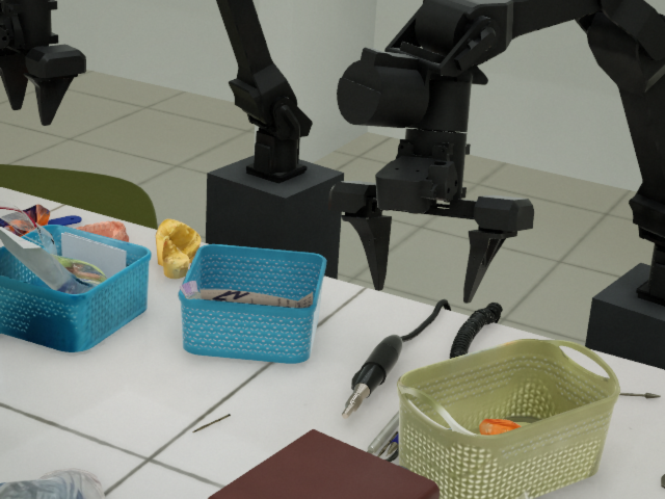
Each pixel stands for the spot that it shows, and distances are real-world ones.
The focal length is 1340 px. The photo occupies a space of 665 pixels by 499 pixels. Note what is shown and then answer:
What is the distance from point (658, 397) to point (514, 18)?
419mm

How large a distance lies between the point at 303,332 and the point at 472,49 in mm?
356

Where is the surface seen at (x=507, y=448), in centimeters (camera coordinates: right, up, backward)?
(14.7, -16.8, -113.0)

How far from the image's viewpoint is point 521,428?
1.13 m

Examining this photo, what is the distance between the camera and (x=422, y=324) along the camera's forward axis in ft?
4.85

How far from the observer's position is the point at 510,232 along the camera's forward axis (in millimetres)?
1226

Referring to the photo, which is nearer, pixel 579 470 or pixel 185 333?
pixel 579 470

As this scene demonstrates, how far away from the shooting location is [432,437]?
115.1 cm

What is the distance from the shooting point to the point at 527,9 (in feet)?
4.09

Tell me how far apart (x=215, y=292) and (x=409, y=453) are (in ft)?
0.93

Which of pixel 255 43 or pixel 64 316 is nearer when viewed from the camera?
pixel 64 316

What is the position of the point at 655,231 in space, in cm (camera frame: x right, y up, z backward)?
(37.0, 2.1, -153.9)

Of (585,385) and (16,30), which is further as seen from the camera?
(16,30)

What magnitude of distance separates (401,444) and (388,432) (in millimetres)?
63

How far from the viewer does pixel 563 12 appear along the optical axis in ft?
4.20

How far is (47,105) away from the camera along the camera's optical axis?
1.61 meters

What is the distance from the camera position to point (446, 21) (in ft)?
3.93
